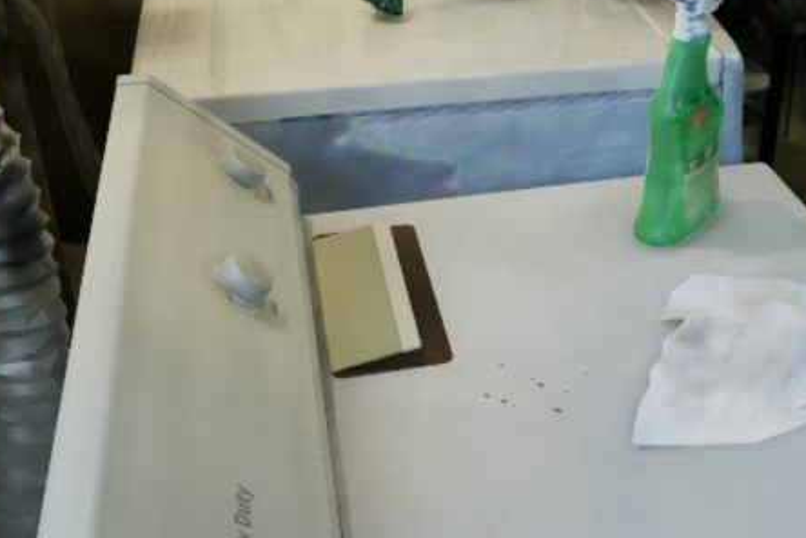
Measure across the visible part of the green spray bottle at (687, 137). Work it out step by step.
Real size ≈ 19.3 cm
Edges: (674, 243), (699, 42)
Apparent size = √((699 − 674)² + (243 − 42)²) = 203 px
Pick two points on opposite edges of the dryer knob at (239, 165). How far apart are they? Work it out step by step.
Real size ≈ 3.8 cm
Edges: (225, 154), (261, 181)
Apparent size = √((261 − 225)² + (181 − 154)²) = 45 px
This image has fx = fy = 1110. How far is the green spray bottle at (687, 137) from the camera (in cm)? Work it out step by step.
Depth = focal length × real size ÷ apparent size = 1110 × 19.3 ÷ 203 = 105.5 cm
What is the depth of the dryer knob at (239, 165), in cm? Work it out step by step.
Depth = focal length × real size ÷ apparent size = 1110 × 3.8 ÷ 45 = 93.7 cm
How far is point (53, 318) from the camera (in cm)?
100.4
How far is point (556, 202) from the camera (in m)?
1.137
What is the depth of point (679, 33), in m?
1.000
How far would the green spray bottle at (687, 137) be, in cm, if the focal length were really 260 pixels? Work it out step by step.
Depth = focal length × real size ÷ apparent size = 260 × 19.3 ÷ 203 = 24.7 cm
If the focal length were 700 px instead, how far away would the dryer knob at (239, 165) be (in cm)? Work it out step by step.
Depth = focal length × real size ÷ apparent size = 700 × 3.8 ÷ 45 = 59.1 cm
